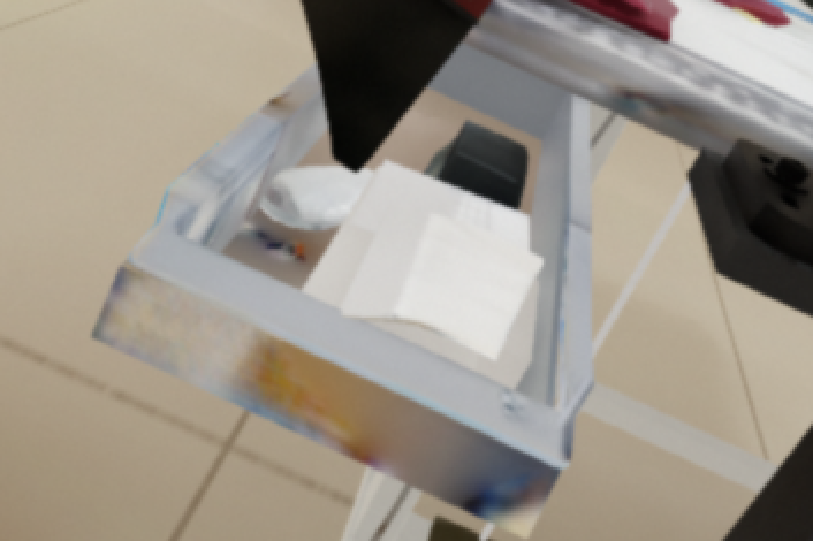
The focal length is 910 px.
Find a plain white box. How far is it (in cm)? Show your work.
Position in the image: (424, 282)
Edge pixels: (364, 257), (522, 303)
Size in pixels = √((522 - 364)² + (303 - 257)²) = 165 px
Physical size ≈ 4.5 cm
Distance = focal length × physical size / size in pixels = 910 × 4.5 / 165 = 24.8 cm
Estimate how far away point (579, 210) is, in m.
0.344
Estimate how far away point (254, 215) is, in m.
0.325
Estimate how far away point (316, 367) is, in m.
0.208
